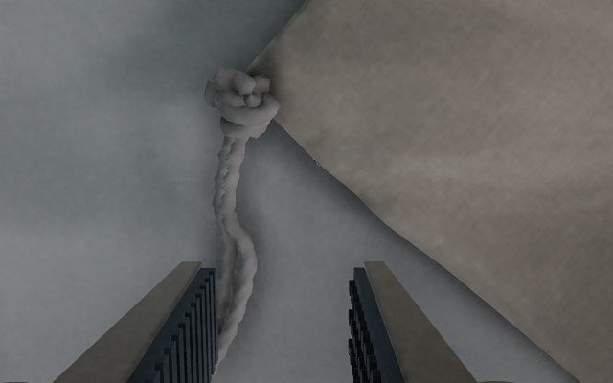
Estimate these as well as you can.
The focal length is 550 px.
Prompt: camera to the spot at x=480, y=219 distance pls
Report lengths in inches.
Response: Approx. 5.3 inches.

Prompt: camera to the spot at x=162, y=101 distance pls
Report lengths in inches.
Response: Approx. 6.1 inches.

Prompt: camera to the spot at x=515, y=60 distance pls
Report lengths in inches.
Response: Approx. 4.7 inches.

